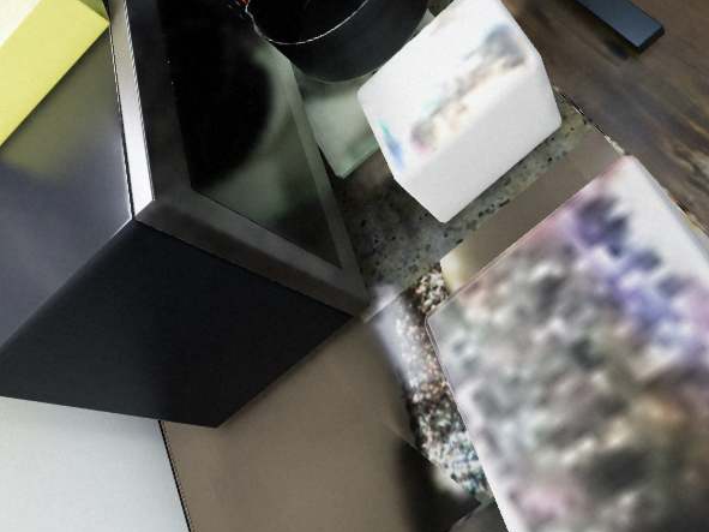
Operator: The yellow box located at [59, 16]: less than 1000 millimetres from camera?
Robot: yes
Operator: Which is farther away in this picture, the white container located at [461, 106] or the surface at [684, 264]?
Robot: the white container located at [461, 106]
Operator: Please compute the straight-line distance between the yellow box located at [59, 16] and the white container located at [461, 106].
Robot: Close to 349 millimetres.
